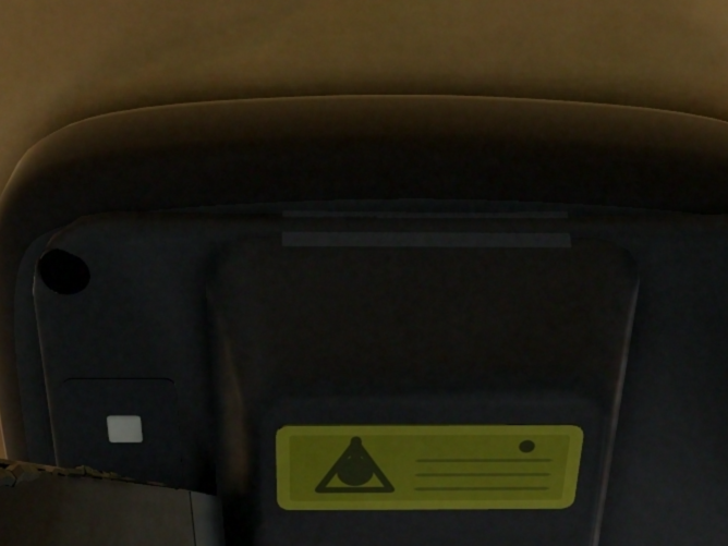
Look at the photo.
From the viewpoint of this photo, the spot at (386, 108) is ten centimetres away.
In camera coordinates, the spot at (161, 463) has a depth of ten centimetres.
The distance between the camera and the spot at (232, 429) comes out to ten centimetres.
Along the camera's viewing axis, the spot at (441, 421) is nine centimetres out.
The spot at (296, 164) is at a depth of nine centimetres.
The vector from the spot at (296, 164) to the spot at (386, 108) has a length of one centimetre.
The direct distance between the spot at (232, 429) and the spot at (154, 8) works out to four centimetres.
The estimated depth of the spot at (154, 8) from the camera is ten centimetres.
